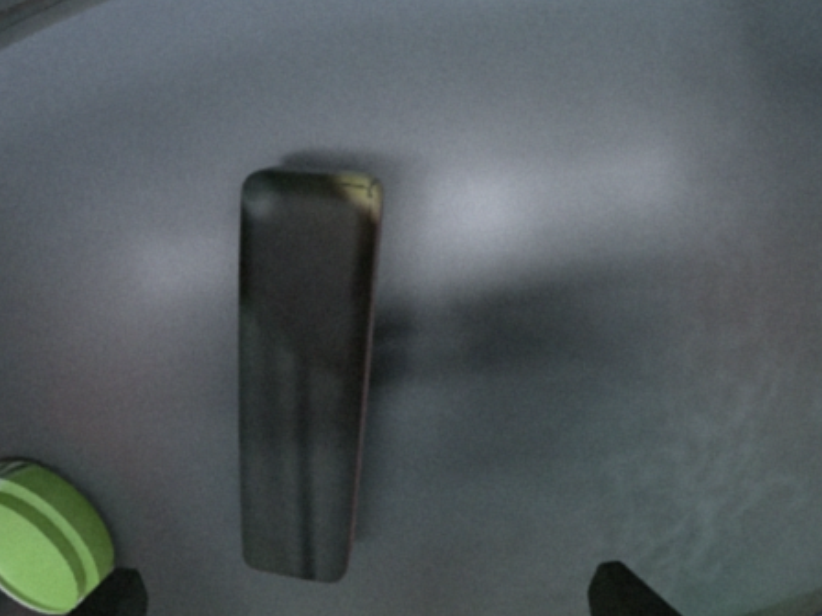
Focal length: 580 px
Please work out how wide the long dark block @ <285, 475> is.
4.2 centimeters.
Which one is closer up, the round tin or the long dark block @ <285, 475>?
The long dark block.
how far between the round tin @ <50, 545> and the long dark block @ <285, 475>
12.7 centimeters.
